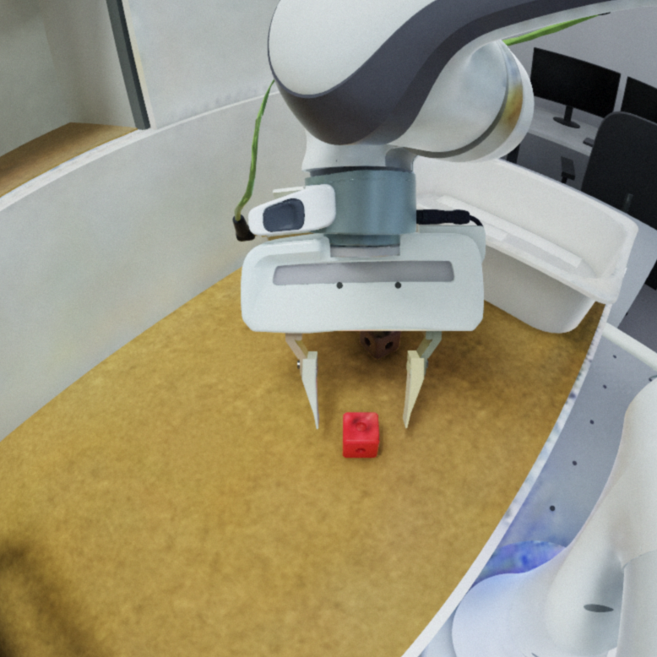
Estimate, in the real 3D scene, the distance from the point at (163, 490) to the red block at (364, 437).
202 mm

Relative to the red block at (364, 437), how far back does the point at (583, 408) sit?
265 mm

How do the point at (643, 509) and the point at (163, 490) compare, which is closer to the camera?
the point at (643, 509)

